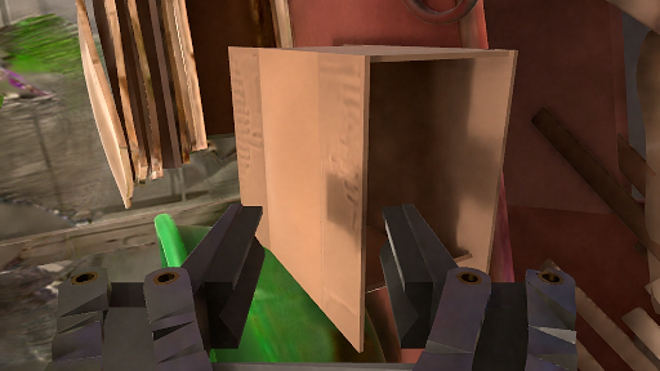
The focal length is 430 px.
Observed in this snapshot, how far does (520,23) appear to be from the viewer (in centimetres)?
59.6

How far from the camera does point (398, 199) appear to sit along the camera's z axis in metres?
0.290

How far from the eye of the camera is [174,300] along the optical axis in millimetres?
96

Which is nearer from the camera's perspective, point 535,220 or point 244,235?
point 244,235

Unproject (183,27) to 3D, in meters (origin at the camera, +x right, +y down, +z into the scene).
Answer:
(-0.119, -0.129, 0.350)

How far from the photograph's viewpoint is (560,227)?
683mm

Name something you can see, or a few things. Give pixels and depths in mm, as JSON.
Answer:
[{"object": "flat brown sheet", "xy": [98, 106], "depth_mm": 400}]

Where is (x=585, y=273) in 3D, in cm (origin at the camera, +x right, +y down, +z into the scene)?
(39.1, 13.5, 65.7)

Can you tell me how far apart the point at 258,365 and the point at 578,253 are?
2.313 feet

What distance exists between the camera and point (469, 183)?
0.227m

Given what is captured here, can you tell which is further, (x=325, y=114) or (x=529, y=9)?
(x=529, y=9)

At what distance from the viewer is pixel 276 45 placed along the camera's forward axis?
43.4 centimetres

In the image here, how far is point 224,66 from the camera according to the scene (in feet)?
1.351

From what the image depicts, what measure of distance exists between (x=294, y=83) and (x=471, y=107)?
0.295 ft

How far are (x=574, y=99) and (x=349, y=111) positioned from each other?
1.605 ft

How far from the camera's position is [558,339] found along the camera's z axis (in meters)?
0.086

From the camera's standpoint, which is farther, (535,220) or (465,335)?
(535,220)

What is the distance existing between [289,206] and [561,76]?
18.86 inches
